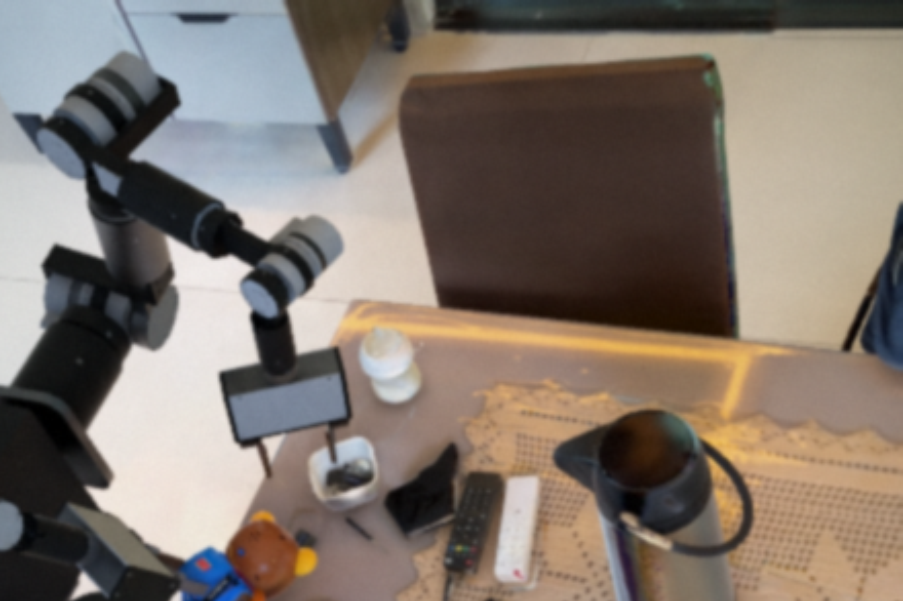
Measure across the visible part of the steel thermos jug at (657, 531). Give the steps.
Real span ≈ 15.9 cm
Edge pixels: (607, 554), (748, 493)
Span in the image = √((748 − 607)² + (554 − 493)²) = 154 px
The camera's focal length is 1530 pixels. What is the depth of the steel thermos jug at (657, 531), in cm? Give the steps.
Distance from the camera = focal length × real span / span in the image = 1530 × 15.9 / 154 = 158.0 cm
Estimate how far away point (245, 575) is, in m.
1.857
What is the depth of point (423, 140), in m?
2.095
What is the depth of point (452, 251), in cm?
220.3
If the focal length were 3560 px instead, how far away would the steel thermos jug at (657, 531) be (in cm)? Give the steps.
Distance from the camera = focal length × real span / span in the image = 3560 × 15.9 / 154 = 367.6 cm
